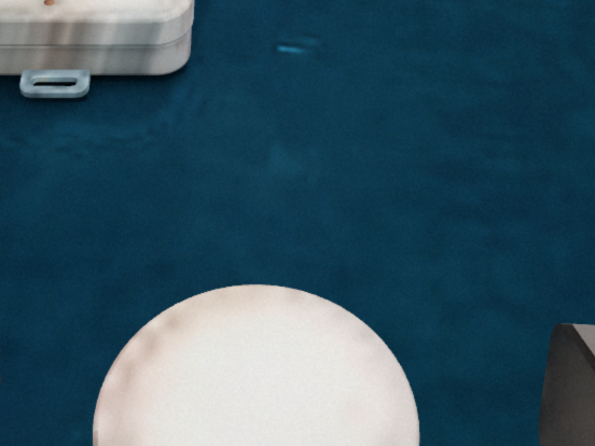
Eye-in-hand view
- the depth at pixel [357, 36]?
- Close to 0.343 m.
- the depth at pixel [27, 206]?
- Close to 0.288 m.
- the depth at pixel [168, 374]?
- Close to 0.159 m.
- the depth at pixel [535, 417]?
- Close to 0.253 m.
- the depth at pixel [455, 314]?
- Close to 0.272 m.
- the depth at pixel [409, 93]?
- Close to 0.326 m.
